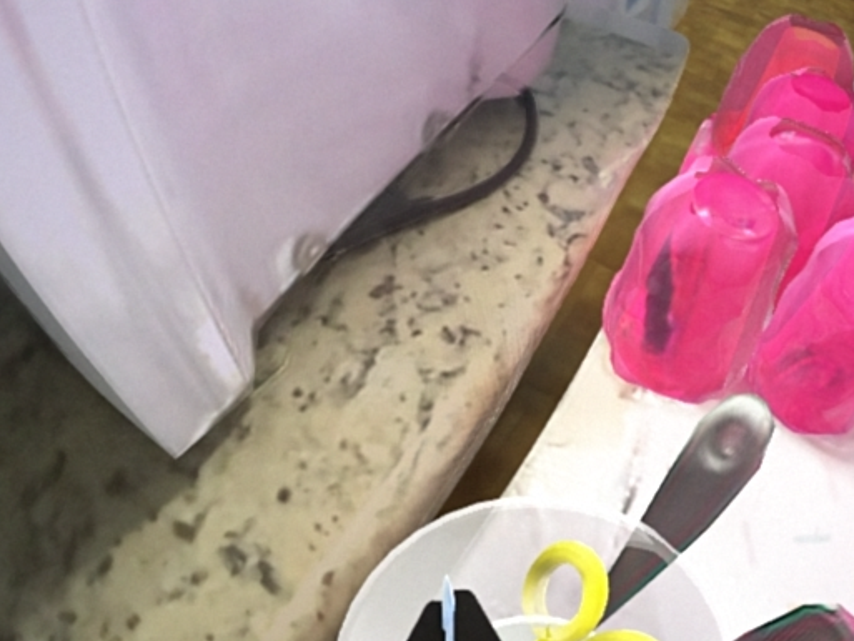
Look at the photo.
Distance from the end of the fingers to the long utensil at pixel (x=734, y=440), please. 3.4 inches
